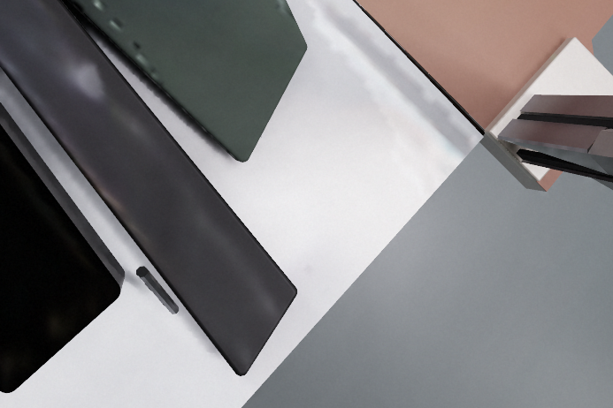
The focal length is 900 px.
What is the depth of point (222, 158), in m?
0.558
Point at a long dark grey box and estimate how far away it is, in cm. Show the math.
Location: (111, 116)
Edge pixels: (85, 178), (159, 121)
Apparent size = sqrt((159 - 85)**2 + (178 - 121)**2) = 93 px
Actual size ~ 5.1 cm
Depth = focal length * actual size / apparent size = 900 * 5.1 / 93 = 49.4 cm
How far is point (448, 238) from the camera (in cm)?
133.1
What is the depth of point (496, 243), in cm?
134.5
